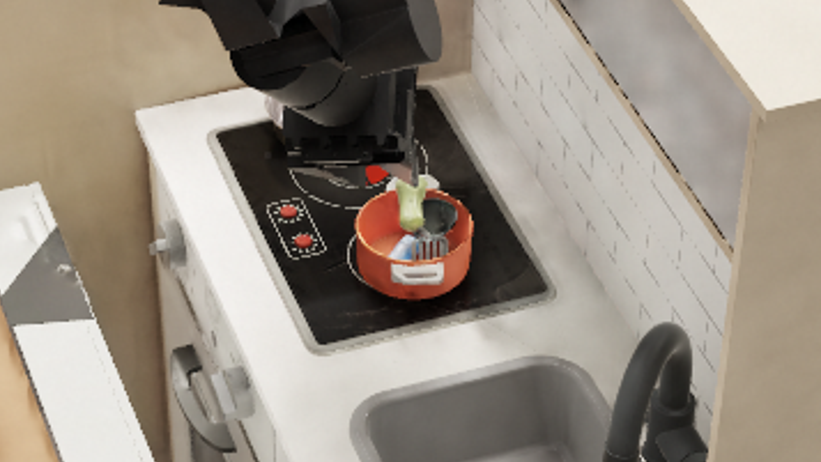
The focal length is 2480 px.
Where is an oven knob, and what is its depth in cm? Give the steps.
Position in the image: (226, 391)
Opposite edges: (225, 369), (241, 418)
Size in pixels = √((241 − 225)² + (418 − 369)²) = 52 px
Actual size ≈ 3.7 cm
Depth = focal length × actual size / size in pixels = 2480 × 3.7 / 52 = 176.5 cm
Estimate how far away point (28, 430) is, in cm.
177.7
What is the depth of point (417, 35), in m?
1.475
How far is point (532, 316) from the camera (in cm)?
175.4
